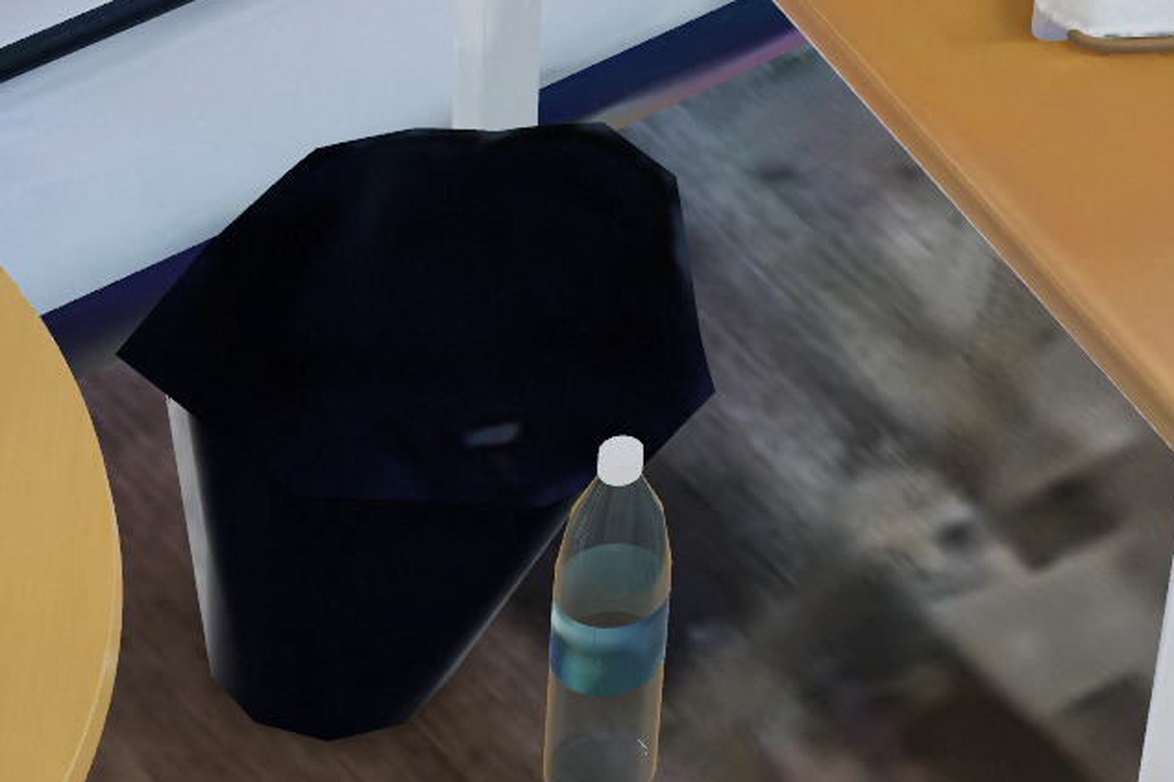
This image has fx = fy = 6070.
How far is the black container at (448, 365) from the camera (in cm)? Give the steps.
Real size ≈ 47.6 cm
Edges: (199, 600), (626, 140)
Apparent size = √((626 - 199)² + (600 - 140)²) = 628 px
Depth = focal length · real size / apparent size = 6070 · 47.6 / 628 = 460.1 cm
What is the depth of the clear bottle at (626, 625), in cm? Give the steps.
Real size ≈ 8.6 cm
Edges: (551, 620), (667, 629)
Apparent size = √((667 - 551)² + (629 - 620)²) = 116 px
Depth = focal length · real size / apparent size = 6070 · 8.6 / 116 = 450.0 cm
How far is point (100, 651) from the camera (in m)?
3.578
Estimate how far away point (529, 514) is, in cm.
442.6
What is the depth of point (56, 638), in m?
3.583
